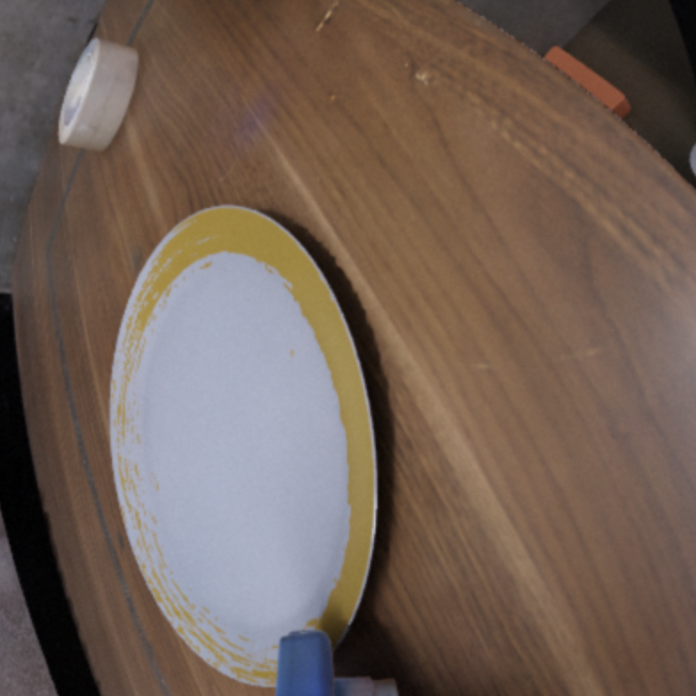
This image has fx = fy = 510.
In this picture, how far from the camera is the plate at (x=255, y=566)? The distance from the camera to the plate at (x=255, y=566) is 243 mm.
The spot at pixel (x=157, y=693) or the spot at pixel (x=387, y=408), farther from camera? Of the two, the spot at pixel (x=157, y=693) and the spot at pixel (x=387, y=408), the farther is the spot at pixel (x=157, y=693).
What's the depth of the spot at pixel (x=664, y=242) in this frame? Relative to the camera, the spot at pixel (x=664, y=242) sits at a depth of 123 mm.
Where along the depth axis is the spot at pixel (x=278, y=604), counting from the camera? The camera sees the spot at pixel (x=278, y=604) at a depth of 230 mm.
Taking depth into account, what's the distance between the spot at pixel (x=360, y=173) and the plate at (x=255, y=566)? Going straight from the spot at pixel (x=360, y=173) to the plate at (x=255, y=566) covers 197 mm.
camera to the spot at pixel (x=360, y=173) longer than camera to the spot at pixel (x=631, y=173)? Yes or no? yes
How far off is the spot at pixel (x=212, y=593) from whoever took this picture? The distance between the lens and the spot at pixel (x=212, y=593) is 274 mm.
